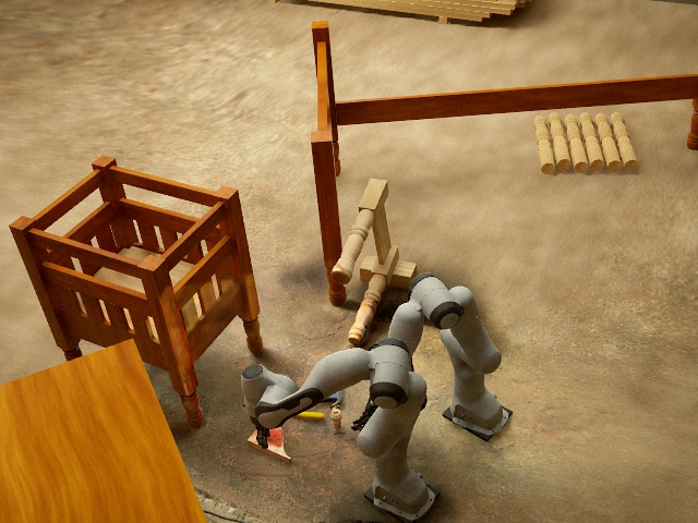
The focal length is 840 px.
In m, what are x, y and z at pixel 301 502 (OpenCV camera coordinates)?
(-0.166, 0.843, 2.936)

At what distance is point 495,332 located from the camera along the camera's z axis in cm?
352.6

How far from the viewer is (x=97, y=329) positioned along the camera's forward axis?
3164 millimetres

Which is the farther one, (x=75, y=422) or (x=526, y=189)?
(x=526, y=189)

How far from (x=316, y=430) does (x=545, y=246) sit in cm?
147.9

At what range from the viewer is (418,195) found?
434.9 centimetres

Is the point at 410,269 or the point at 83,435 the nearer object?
the point at 83,435

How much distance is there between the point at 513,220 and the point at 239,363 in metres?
1.543

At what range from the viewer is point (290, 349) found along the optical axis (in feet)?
11.596

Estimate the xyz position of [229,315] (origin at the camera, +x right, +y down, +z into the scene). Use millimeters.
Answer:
(-463, 209, 3263)

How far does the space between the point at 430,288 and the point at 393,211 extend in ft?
5.114

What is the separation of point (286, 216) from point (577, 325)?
1.567 metres

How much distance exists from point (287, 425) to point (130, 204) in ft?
3.514

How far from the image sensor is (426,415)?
3205mm

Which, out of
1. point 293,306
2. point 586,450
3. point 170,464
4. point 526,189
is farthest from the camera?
point 526,189

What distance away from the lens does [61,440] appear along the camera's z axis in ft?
6.579

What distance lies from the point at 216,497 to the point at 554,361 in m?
1.424

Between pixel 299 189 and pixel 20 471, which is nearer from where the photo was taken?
pixel 20 471

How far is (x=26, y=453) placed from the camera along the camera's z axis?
1.982m

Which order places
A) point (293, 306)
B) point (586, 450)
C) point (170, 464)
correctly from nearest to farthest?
point (170, 464), point (586, 450), point (293, 306)

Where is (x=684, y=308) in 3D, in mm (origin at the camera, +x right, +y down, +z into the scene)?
(1420, 201, 3561)

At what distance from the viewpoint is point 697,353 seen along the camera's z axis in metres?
3.357

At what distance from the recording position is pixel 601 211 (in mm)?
4132
